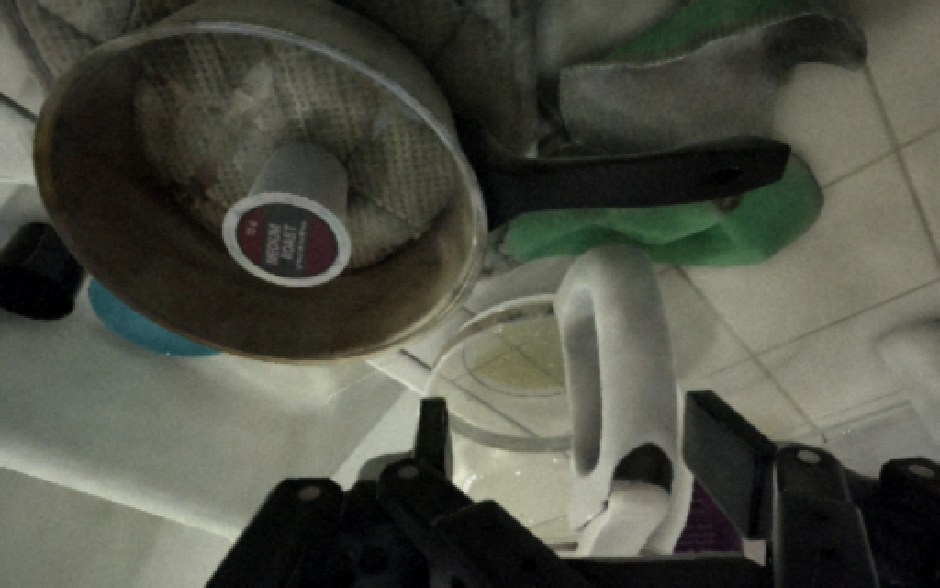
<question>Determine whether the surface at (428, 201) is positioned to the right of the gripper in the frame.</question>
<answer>No.</answer>
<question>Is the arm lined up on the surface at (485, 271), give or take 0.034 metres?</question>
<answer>Yes.</answer>
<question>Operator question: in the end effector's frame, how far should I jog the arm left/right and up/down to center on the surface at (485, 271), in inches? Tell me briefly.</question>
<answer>It's 0.5 inches to the left and 0.6 inches up.</answer>
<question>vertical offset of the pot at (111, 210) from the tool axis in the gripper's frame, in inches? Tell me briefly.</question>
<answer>Move the gripper 2.1 inches up.</answer>
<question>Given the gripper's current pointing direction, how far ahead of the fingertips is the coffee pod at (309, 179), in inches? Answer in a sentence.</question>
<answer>Projected onto the approach axis, the distance from the fingertips to the coffee pod at (309, 179) comes to 3.2 inches.</answer>
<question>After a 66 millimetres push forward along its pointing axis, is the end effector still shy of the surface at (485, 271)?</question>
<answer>Yes.</answer>
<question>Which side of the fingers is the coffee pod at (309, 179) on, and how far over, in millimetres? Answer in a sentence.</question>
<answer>The horizontal offset in the image from the tool tip to the coffee pod at (309, 179) is 87 millimetres to the left.</answer>
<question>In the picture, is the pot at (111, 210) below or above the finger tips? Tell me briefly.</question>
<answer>In the picture, the pot at (111, 210) is above the finger tips.</answer>
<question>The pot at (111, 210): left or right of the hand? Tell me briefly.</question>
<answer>The pot at (111, 210) lies to the gripper's left.</answer>
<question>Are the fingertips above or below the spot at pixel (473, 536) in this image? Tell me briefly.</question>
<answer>The fingertips appear above the spot at pixel (473, 536) in the image.</answer>
